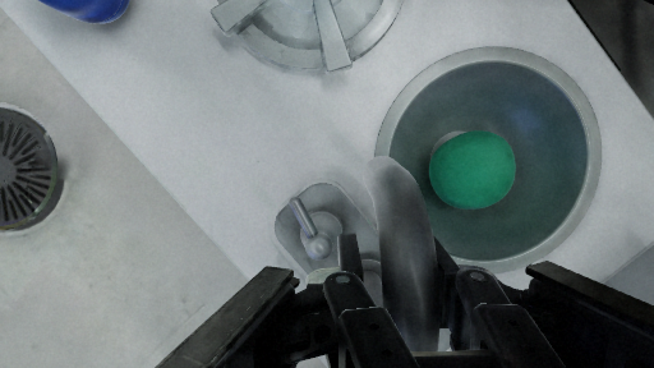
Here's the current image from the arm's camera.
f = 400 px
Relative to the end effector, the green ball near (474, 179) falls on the right.
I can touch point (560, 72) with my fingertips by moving 14.3 cm to the right, 7.4 cm up and 13.0 cm forward.
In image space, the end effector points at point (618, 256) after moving down.
